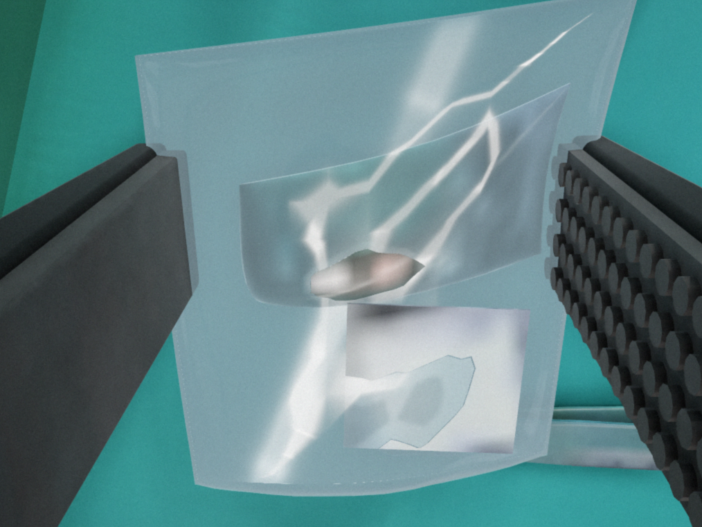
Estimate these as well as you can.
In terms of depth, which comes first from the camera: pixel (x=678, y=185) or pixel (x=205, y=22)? Pixel (x=678, y=185)
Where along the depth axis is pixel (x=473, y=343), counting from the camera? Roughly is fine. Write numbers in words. Eleven centimetres
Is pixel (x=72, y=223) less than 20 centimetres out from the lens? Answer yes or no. Yes
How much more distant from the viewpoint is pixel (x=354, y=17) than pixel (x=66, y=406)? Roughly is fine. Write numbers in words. Six centimetres
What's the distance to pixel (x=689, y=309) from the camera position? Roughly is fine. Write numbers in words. Six centimetres
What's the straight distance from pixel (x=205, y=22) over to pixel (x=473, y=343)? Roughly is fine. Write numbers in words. Seven centimetres
